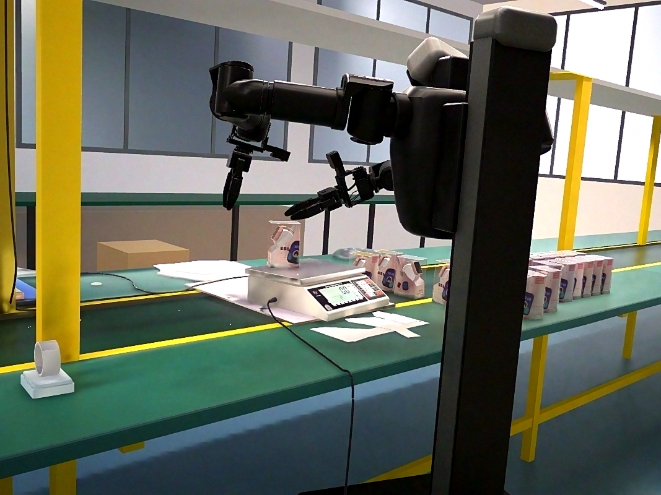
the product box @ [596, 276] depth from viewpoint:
2.33 m.
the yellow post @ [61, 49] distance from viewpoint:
1.24 m.
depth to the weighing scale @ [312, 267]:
1.96 m.
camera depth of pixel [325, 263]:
2.04 m.
